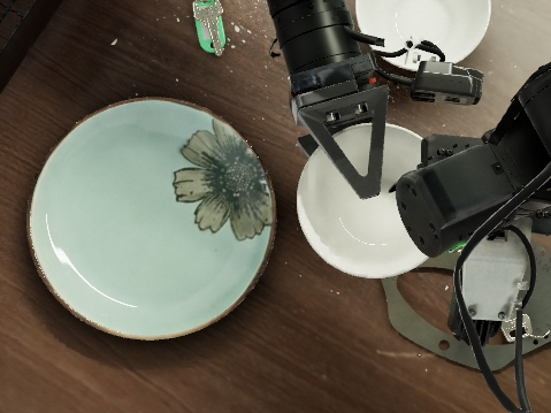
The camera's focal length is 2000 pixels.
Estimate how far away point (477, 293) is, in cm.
139.3
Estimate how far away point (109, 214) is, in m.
1.631
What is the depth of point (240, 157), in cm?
163.7
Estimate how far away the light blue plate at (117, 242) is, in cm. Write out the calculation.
Real size ≈ 20.0 cm
Edges: (26, 218), (275, 218)
Size in pixels = 275 − 26 = 249 px
Distance = focal length × real size / size in pixels = 2000 × 20.0 / 249 = 160.6 cm
